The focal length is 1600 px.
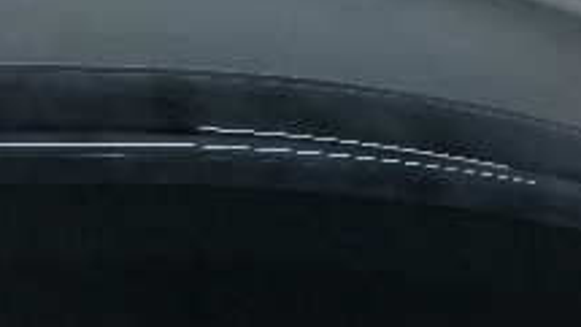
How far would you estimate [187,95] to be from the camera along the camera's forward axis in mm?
178

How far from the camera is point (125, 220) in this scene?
0.567 feet

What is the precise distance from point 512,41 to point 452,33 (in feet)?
0.03

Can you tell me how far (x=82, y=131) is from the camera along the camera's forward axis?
171 millimetres

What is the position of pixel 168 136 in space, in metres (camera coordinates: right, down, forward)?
(-0.013, -0.003, 0.172)

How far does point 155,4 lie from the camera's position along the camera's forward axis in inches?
8.91

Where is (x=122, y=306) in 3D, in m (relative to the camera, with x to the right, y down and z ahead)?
(-0.019, 0.016, 0.179)

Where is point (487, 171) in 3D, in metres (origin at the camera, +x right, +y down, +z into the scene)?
(0.022, 0.001, 0.182)

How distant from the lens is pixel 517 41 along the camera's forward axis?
0.24 meters

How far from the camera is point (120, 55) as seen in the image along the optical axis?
23.0 cm

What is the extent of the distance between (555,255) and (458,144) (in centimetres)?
1.8

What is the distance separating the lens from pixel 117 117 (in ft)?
0.57

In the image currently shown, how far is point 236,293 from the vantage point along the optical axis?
7.11 inches

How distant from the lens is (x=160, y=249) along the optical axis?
0.17 m

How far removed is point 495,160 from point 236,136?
0.03 metres
